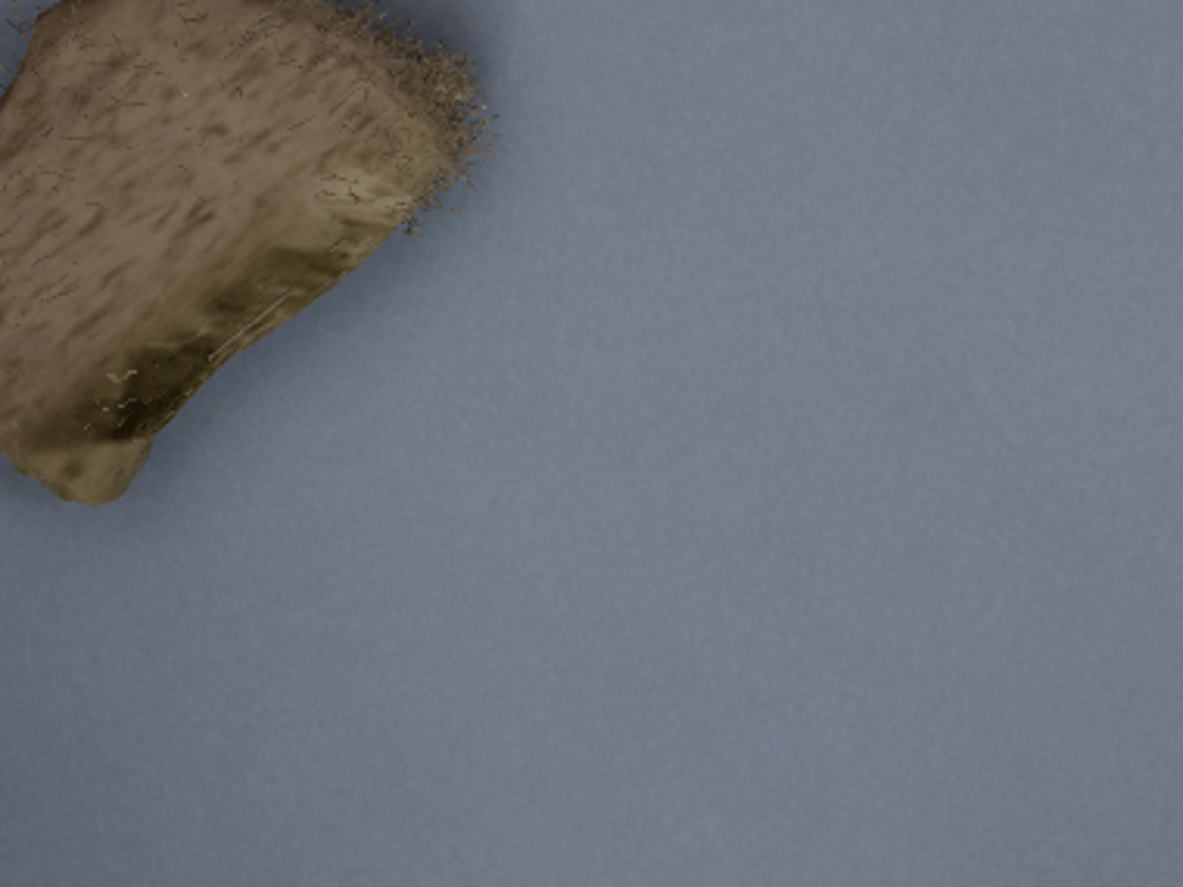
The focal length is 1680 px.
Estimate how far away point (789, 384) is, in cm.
29.2
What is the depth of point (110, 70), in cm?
24.5
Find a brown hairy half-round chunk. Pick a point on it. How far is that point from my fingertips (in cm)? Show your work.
Where the fingertips would meet: pixel (657, 802), depth ≈ 10.0 cm
Brown hairy half-round chunk: pixel (138, 163), depth ≈ 25.1 cm
Forward = object depth − fingertip depth = 25.1 − 10.0 = 15.1 cm
Right of the fingertips ≈ -8.6 cm
Down from the fingertips ≈ -4.9 cm
Total distance = √(forward² + right² + down²) = √(15.1² + (-8.6)² + (-4.9)²) = 18.1 cm
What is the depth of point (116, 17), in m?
0.244
